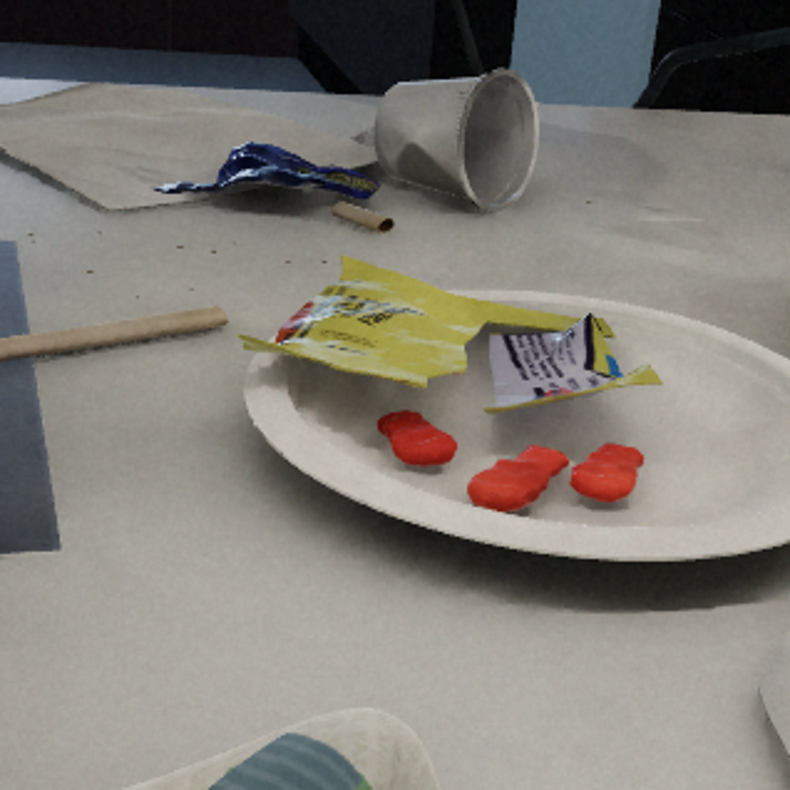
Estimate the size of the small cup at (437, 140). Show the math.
Actual size: about 6.0 cm
Opposite edges: (375, 140), (539, 140)
Apparent size = 539 - 375 = 164 px
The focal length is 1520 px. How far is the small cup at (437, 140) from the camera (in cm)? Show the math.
Distance = focal length * actual size / apparent size = 1520 * 6.0 / 164 = 55.6 cm
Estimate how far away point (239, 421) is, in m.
0.371
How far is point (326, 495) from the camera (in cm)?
34.3
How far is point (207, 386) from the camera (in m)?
0.386
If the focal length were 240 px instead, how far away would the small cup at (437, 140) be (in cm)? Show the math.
Distance = focal length * actual size / apparent size = 240 * 6.0 / 164 = 8.8 cm
